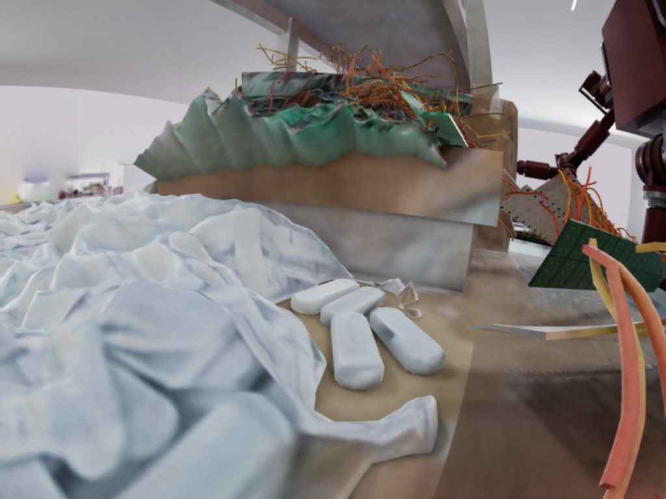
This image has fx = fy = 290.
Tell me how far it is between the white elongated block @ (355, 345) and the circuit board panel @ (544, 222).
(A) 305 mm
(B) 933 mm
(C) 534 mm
(A) 305 mm

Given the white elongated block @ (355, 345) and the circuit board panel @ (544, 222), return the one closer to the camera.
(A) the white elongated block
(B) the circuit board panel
(A) the white elongated block

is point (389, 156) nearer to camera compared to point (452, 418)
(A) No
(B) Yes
(A) No

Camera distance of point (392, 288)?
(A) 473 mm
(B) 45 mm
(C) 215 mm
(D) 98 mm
(C) 215 mm

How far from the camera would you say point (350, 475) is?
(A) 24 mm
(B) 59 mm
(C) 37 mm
(B) 59 mm

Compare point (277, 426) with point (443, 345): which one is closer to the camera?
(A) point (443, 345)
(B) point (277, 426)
(B) point (277, 426)

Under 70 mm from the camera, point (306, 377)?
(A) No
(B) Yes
(A) No

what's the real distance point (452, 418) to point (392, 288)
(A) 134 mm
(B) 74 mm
(A) 134 mm

